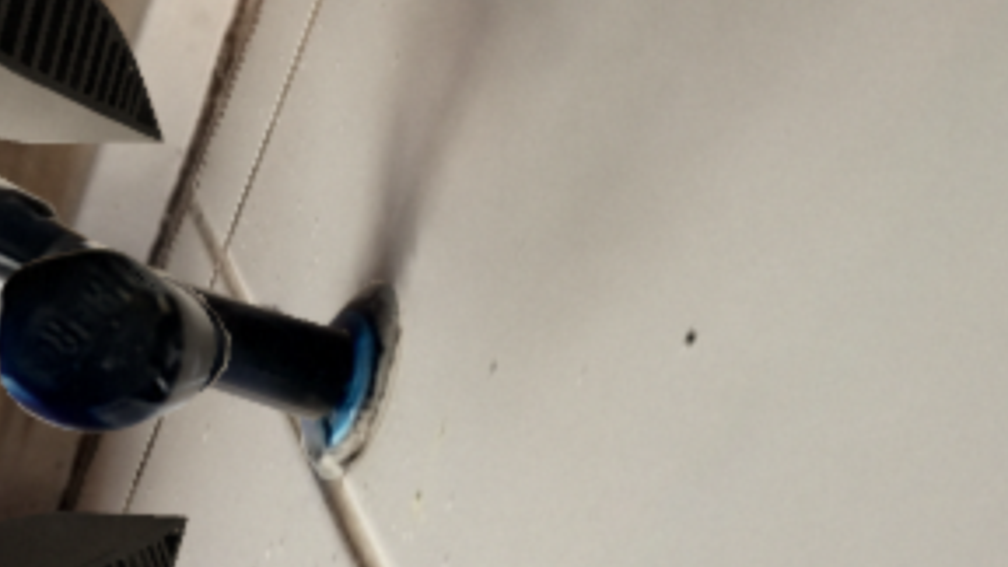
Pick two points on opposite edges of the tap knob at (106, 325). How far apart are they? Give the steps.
Real span: about 2.8 cm
Opposite edges: (106, 249), (106, 430)
Span in pixels = 430 - 249 = 181 px
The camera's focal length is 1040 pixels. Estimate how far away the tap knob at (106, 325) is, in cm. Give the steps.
Depth = focal length * real span / span in pixels = 1040 * 2.8 / 181 = 16.1 cm
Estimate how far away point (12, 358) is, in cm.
15.8
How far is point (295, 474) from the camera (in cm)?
25.4
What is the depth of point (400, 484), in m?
0.203
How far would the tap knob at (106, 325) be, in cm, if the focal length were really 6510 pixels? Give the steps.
Depth = focal length * real span / span in pixels = 6510 * 2.8 / 181 = 100.7 cm
